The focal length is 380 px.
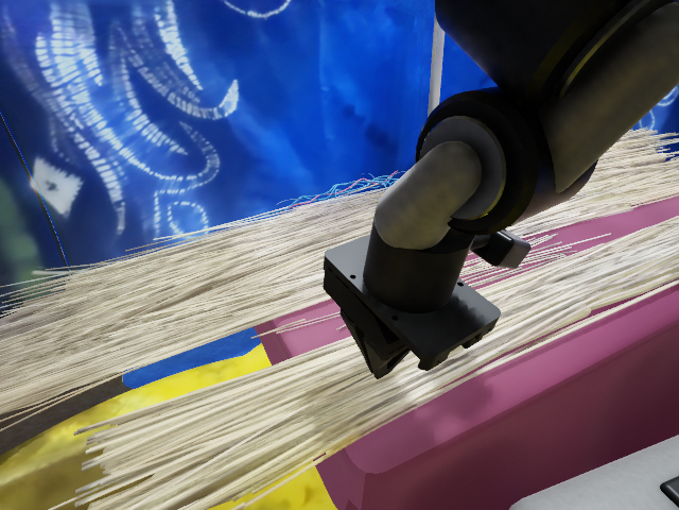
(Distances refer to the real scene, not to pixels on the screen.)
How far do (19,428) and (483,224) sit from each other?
0.717 metres

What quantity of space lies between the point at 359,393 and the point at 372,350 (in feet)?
0.277

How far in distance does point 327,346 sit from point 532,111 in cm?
26.2

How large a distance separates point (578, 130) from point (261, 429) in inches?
9.90

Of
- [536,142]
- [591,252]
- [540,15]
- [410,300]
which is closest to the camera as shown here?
[540,15]

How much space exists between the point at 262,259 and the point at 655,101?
39.5 centimetres

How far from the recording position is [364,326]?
24.6cm

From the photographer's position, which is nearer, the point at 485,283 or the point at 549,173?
the point at 549,173

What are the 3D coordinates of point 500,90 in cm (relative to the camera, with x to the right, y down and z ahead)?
(5.9, -6.1, 14.7)

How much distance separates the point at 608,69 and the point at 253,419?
11.00 inches

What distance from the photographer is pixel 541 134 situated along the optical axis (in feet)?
0.453

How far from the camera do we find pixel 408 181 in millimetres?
166

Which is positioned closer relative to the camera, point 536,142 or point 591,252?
point 536,142

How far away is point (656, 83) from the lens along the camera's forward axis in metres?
0.117

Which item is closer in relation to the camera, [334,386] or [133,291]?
[334,386]

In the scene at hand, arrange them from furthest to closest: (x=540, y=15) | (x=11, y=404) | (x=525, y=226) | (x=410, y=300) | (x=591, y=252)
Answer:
(x=525, y=226) > (x=591, y=252) > (x=11, y=404) > (x=410, y=300) > (x=540, y=15)

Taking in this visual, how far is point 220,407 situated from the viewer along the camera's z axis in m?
0.287

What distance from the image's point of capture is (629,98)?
0.121 meters

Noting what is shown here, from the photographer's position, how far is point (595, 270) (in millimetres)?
455

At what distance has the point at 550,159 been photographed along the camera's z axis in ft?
0.461

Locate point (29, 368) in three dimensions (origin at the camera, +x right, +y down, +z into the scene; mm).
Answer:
(-286, 104, 336)

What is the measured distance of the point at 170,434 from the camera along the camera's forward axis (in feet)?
0.900

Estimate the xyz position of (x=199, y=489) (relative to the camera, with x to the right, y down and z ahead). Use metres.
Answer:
(-0.091, 0.152, 0.244)
